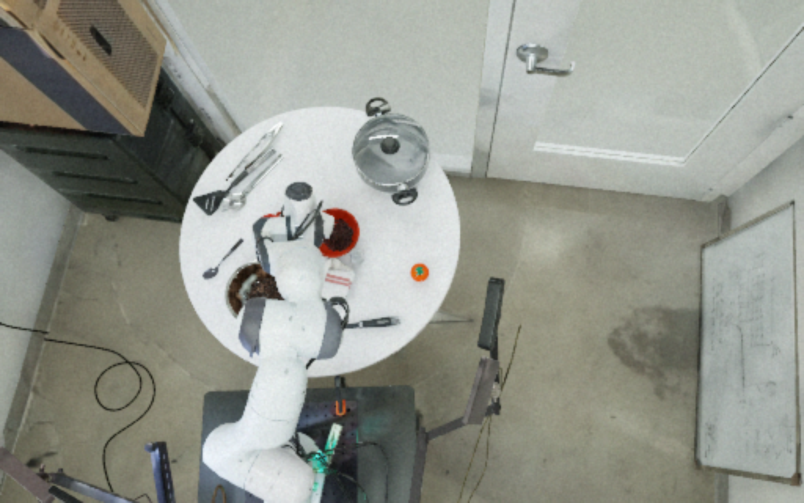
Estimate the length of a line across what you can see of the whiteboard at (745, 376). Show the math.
Physical size ~ 91.0 cm
Edges: (742, 224), (748, 477)
Apparent size = sqrt((748 - 742)**2 + (477 - 224)**2) = 253 px
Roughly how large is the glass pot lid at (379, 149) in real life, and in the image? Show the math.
Physical size ~ 24.6 cm
Edges: (351, 149), (429, 149)
Apparent size = 429 - 351 = 78 px
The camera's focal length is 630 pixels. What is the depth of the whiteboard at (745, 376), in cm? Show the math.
Distance from the camera = focal length * physical size / apparent size = 630 * 91.0 / 253 = 226.6 cm
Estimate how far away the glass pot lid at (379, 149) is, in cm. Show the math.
Distance from the camera = focal length * physical size / apparent size = 630 * 24.6 / 78 = 198.7 cm
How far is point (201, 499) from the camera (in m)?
1.734
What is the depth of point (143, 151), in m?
2.141
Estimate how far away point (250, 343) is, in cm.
124.5
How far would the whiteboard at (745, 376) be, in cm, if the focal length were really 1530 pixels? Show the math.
Distance from the camera = focal length * physical size / apparent size = 1530 * 91.0 / 253 = 550.3 cm
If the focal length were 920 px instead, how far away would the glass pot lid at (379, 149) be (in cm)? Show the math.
Distance from the camera = focal length * physical size / apparent size = 920 * 24.6 / 78 = 290.2 cm
